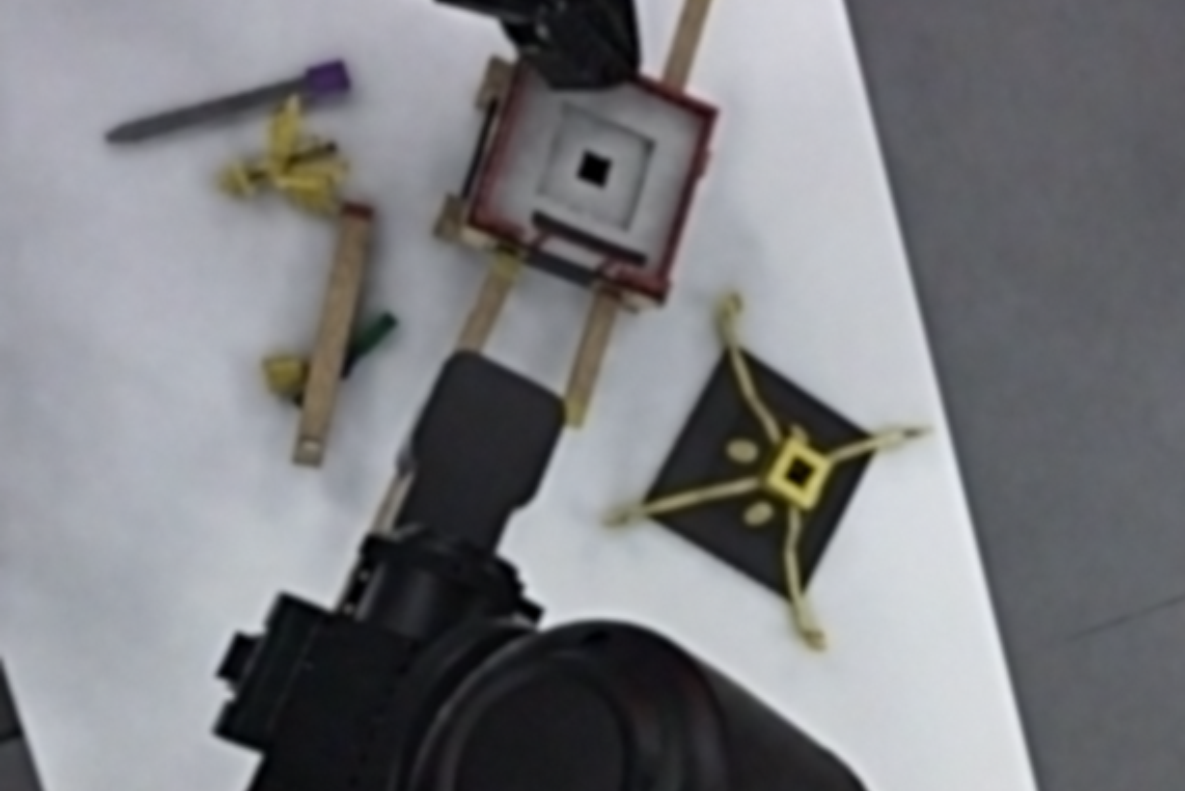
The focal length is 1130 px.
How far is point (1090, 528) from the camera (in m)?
1.815
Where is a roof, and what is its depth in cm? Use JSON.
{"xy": [768, 437], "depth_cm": 70.8}
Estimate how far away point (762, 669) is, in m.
0.744
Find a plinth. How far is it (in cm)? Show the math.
Position in the image: (584, 212)
Endpoints: (488, 141), (691, 206)
Size in the image = √((691 − 488)² + (206 − 141)²) = 213 px
Real size ≈ 11.5 cm
Depth = focal length × real size ÷ size in the image = 1130 × 11.5 ÷ 213 = 61.0 cm
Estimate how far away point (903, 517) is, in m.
0.780
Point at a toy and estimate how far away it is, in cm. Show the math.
Position in the image: (335, 82)
Endpoints: (106, 138), (348, 74)
Size in the image = √((348 − 106)² + (138 − 74)²) = 250 px
Real size ≈ 13.5 cm
Depth = focal length × real size ÷ size in the image = 1130 × 13.5 ÷ 250 = 61.0 cm
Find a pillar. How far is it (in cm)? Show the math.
Position in the image: (345, 291)
Endpoints: (305, 466), (359, 203)
Size in the image = √((359 − 305)² + (466 − 203)²) = 268 px
Real size ≈ 15.5 cm
Depth = focal length × real size ÷ size in the image = 1130 × 15.5 ÷ 268 = 65.4 cm
